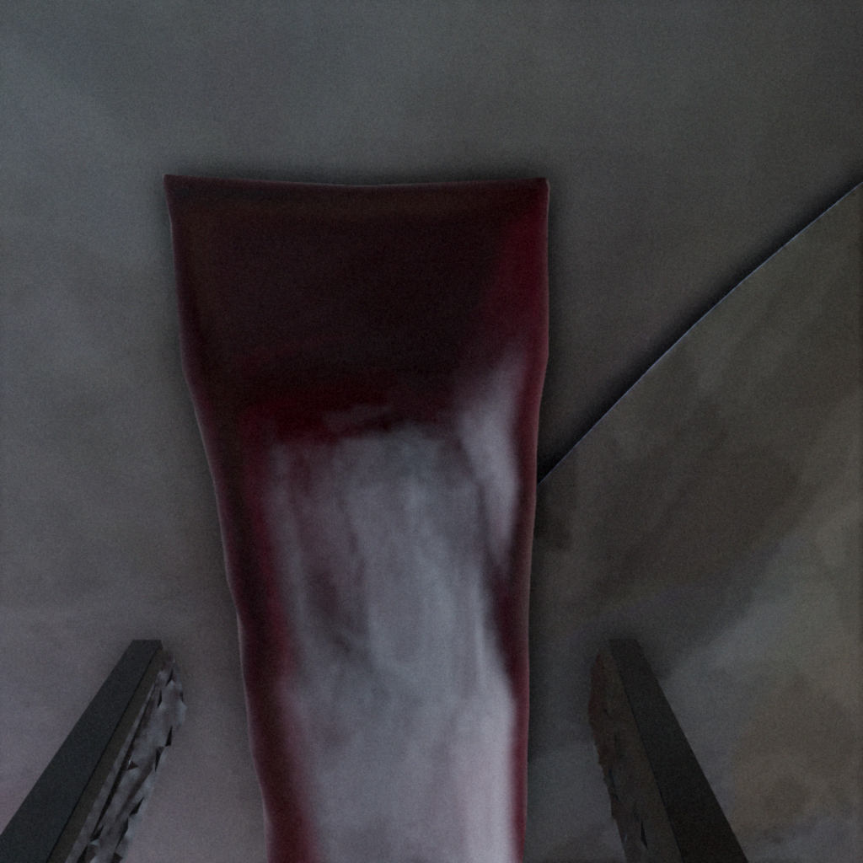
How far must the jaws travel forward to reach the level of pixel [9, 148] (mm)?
19 millimetres

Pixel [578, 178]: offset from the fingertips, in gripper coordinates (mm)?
Right by 28 millimetres; up by 75 millimetres; forward by 17 millimetres

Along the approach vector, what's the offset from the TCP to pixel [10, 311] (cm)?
1.8 centimetres

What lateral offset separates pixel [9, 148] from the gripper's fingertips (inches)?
Left by 2.0 inches

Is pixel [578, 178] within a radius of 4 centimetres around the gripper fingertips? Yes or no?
No

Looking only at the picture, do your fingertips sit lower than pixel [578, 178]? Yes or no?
Yes

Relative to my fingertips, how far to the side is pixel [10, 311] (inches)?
Left by 2.2 inches

